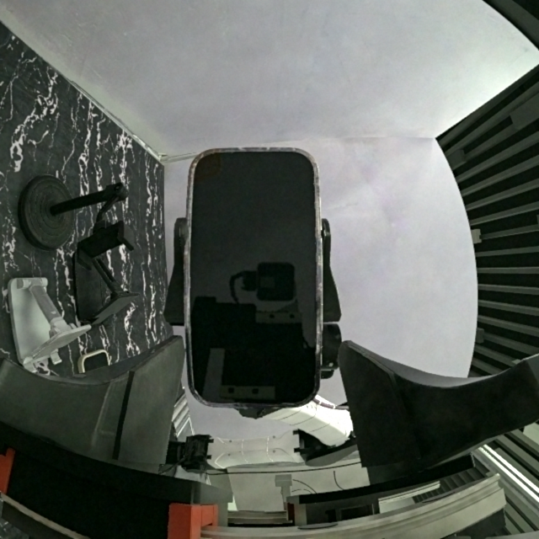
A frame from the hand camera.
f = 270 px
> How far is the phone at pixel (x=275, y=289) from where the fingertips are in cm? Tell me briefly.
2.6 centimetres, roughly.
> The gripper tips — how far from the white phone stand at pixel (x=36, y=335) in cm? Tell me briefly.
32.9 centimetres away.
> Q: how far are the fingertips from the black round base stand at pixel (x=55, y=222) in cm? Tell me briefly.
Distance is 36.0 centimetres.
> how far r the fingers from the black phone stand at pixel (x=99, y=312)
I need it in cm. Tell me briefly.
Roughly 33.8 centimetres.
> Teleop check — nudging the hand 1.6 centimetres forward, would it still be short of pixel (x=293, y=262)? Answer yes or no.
yes
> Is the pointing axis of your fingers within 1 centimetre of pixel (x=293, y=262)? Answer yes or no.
no
